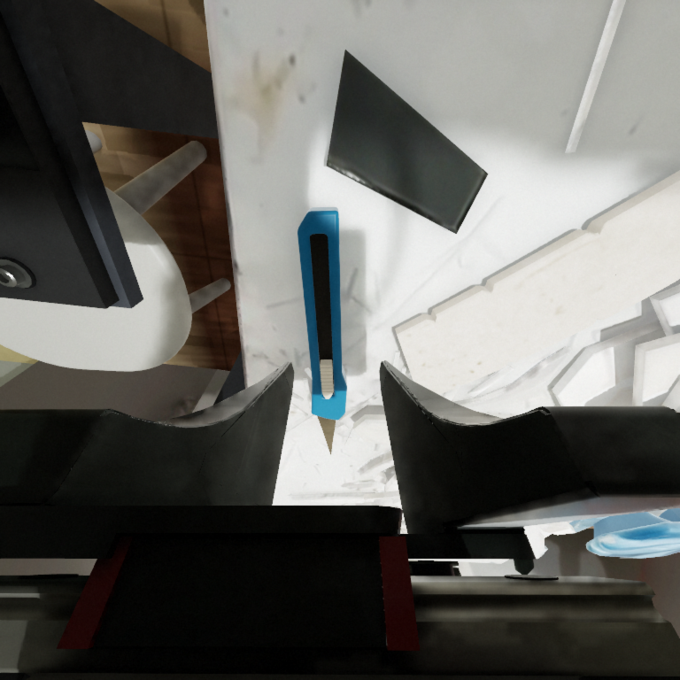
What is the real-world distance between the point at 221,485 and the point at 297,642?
5.5cm

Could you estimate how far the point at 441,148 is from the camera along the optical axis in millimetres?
109

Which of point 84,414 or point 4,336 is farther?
point 4,336

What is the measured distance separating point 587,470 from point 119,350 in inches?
18.52

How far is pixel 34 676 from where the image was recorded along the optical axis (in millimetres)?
24

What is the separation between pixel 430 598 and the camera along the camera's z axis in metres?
0.028

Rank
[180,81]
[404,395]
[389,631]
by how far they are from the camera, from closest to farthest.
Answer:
[389,631] → [404,395] → [180,81]

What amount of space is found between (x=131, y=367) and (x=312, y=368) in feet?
1.167

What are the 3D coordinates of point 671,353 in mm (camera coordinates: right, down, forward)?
(191, 8, 149)

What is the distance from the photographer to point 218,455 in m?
0.066

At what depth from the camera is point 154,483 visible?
44 mm

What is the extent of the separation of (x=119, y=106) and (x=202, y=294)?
1.309 feet

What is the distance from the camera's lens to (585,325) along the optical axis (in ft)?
0.512

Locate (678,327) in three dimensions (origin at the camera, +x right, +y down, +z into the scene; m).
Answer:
(0.200, -0.008, 0.152)

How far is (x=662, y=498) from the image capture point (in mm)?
29

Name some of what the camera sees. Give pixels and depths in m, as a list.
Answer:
- thin white strip (609, 35): 0.094 m
- long beige foam offcut (445, 338): 0.163 m
- blue utility knife (325, 374): 0.172 m

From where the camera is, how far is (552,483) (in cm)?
3.3

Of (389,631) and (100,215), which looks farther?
(100,215)
